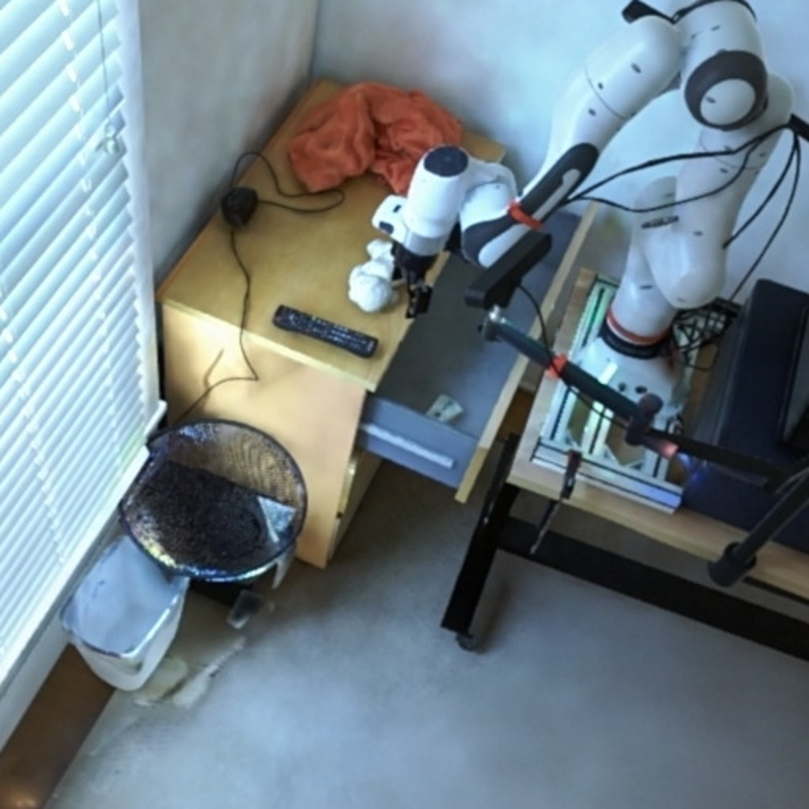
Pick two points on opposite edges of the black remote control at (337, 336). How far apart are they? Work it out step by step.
Actual size ≈ 20.9 cm
Edge pixels: (274, 314), (375, 350)
Apparent size = √((375 - 274)² + (350 - 314)²) = 107 px
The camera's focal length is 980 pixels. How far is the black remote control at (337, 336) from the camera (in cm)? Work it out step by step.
Distance from the camera = focal length · actual size / apparent size = 980 · 20.9 / 107 = 191.4 cm
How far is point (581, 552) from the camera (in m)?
2.47
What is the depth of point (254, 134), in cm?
221.5
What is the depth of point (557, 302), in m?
2.65
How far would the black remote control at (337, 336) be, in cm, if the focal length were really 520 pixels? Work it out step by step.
Distance from the camera = focal length · actual size / apparent size = 520 · 20.9 / 107 = 101.6 cm
